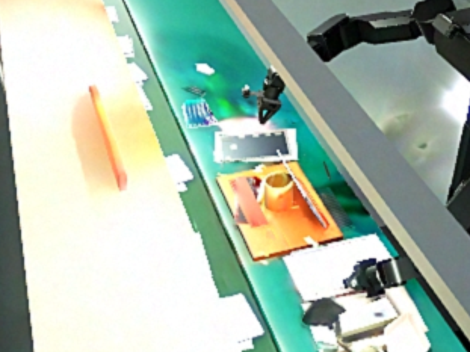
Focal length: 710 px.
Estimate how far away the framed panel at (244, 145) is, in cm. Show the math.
Real size ≈ 25.9 cm
Edges: (219, 148), (290, 142)
Size in the image = sqrt((290 - 219)^2 + (148 - 142)^2) = 71 px
Distance = focal length * real size / size in the image = 710 * 25.9 / 71 = 259.0 cm
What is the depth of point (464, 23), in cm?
210.2
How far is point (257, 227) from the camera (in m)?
2.245
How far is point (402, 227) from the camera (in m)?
1.063
